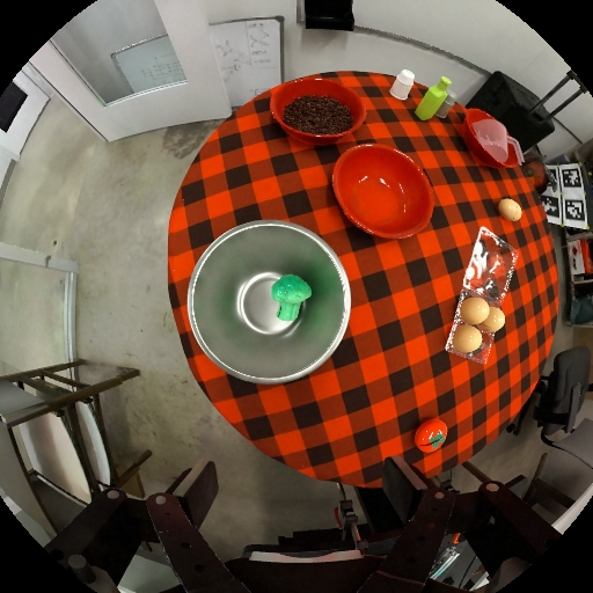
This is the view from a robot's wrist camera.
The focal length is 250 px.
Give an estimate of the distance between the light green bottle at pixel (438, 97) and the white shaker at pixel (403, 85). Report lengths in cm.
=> 8.7 centimeters
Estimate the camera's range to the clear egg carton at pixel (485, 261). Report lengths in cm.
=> 35.6 centimeters
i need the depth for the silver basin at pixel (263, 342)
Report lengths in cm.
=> 34.5 centimeters
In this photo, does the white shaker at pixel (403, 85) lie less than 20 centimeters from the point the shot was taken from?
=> No
